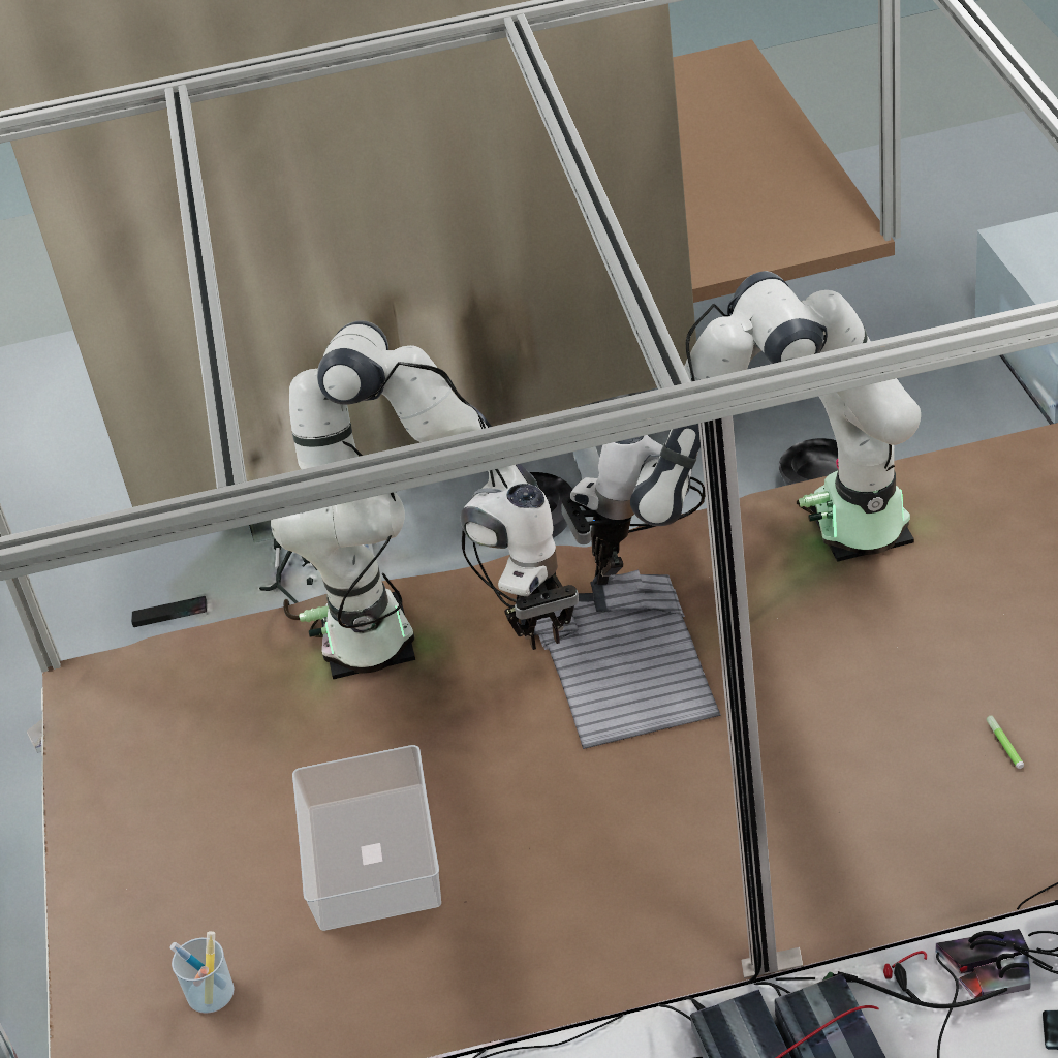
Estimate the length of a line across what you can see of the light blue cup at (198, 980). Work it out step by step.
Actual span: about 8.6 cm
Edges: (180, 986), (229, 971)
Span in the image = sqrt((229 - 180)^2 + (986 - 971)^2) = 51 px
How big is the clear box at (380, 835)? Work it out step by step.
Actual span: about 25.1 cm
Edges: (299, 849), (431, 827)
Span in the image = sqrt((431 - 299)^2 + (849 - 827)^2) = 134 px
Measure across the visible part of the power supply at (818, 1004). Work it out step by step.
Actual span: about 12.8 cm
Edges: (780, 1024), (850, 989)
Span in the image = sqrt((850 - 780)^2 + (1024 - 989)^2) = 78 px
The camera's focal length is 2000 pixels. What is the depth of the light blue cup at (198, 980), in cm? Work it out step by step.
Depth = focal length * actual span / span in the image = 2000 * 8.6 / 51 = 337.3 cm
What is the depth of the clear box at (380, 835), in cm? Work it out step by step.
Depth = focal length * actual span / span in the image = 2000 * 25.1 / 134 = 374.6 cm
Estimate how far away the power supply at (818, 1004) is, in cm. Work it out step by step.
Depth = focal length * actual span / span in the image = 2000 * 12.8 / 78 = 328.2 cm
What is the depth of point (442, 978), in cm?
344.3
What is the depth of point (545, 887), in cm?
356.6
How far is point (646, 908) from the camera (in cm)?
350.3
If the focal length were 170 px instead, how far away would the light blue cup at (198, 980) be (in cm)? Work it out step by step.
Depth = focal length * actual span / span in the image = 170 * 8.6 / 51 = 28.7 cm
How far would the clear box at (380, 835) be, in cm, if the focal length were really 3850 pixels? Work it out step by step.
Depth = focal length * actual span / span in the image = 3850 * 25.1 / 134 = 721.2 cm
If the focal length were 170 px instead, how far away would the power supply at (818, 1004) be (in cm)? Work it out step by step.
Depth = focal length * actual span / span in the image = 170 * 12.8 / 78 = 27.9 cm
